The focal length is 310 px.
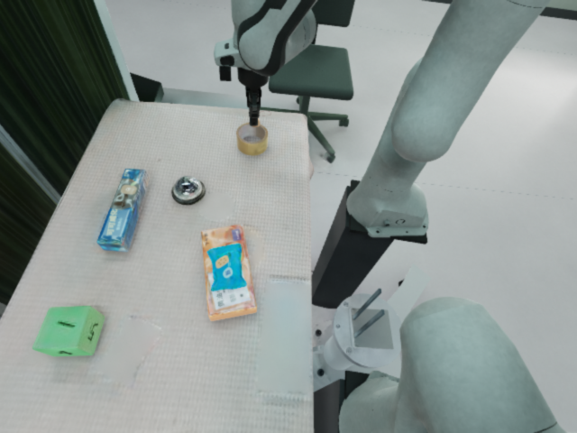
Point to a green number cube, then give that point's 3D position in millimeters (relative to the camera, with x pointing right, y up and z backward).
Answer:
[75,330], at (-376, -201, -554)

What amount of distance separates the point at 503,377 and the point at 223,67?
72.4 cm

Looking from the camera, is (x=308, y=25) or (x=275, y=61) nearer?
(x=275, y=61)

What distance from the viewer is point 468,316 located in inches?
11.96

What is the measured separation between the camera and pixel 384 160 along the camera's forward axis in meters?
0.655

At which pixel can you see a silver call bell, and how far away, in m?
(188, 187), 0.785 m

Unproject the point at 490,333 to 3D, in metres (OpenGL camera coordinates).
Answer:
(0.193, -0.111, -0.294)

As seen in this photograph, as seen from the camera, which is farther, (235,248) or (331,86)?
(331,86)

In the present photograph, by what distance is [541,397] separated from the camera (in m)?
0.273

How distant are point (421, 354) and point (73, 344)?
561 mm

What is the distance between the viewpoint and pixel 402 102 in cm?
52.2

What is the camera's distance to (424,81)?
1.589ft

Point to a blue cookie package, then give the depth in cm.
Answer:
(116, 223), 71.0 cm

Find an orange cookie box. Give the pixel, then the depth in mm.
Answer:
[219,305], 635 mm

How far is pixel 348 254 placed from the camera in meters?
0.940

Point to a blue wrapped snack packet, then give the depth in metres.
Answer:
(223, 258), 0.673 metres

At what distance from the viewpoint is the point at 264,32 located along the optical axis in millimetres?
527

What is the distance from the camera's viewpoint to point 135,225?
0.754 meters

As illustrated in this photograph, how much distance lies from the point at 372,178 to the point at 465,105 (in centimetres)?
25.9

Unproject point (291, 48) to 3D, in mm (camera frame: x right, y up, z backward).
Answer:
(6, 312, -577)

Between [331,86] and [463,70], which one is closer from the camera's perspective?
[463,70]

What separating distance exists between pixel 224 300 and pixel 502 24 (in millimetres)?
636
